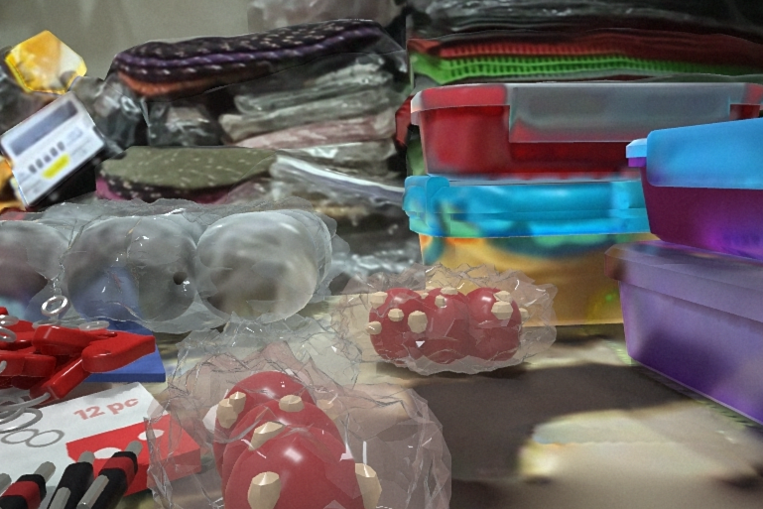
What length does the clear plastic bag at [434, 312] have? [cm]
about 9 cm

